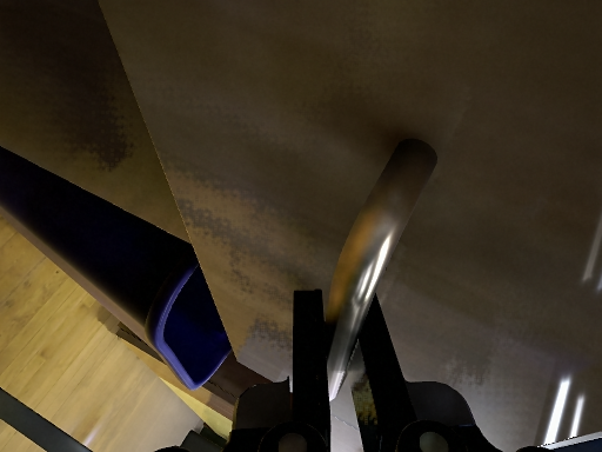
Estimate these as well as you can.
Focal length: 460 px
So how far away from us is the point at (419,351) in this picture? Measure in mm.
154 mm

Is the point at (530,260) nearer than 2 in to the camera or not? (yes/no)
no

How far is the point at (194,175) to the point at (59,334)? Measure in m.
1.288 m

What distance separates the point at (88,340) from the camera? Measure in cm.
136.4 cm

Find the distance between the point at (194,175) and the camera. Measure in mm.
137 mm

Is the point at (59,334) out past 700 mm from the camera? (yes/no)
yes

